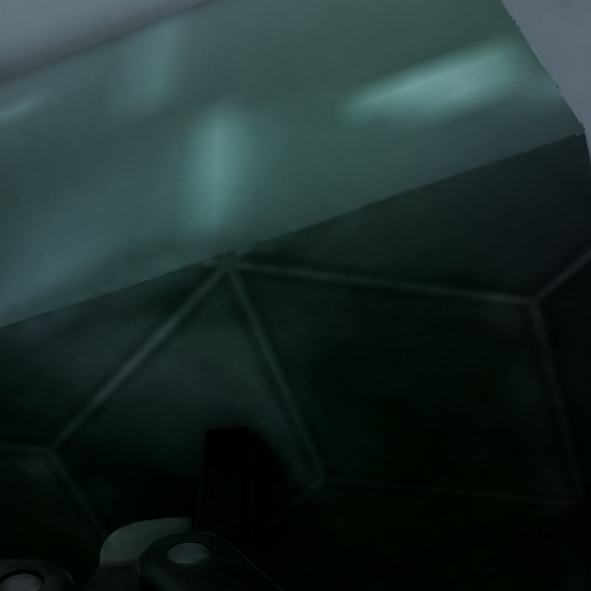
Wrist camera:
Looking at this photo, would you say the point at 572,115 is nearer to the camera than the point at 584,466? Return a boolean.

True

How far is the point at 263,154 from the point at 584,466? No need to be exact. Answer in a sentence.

In the real scene, the point at 263,154 and the point at 584,466 are separated by 7 centimetres, point to point.

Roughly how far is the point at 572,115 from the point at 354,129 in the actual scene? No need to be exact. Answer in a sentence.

Taking depth into account, the point at 572,115 and the point at 354,129 are 3 centimetres apart.

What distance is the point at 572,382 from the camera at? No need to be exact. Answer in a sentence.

The point at 572,382 lies at roughly 15 centimetres from the camera.

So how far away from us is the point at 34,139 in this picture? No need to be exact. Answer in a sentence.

The distance between the lens and the point at 34,139 is 20 centimetres.

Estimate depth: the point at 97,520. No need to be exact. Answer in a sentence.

From where the picture was taken, the point at 97,520 is about 16 centimetres away.

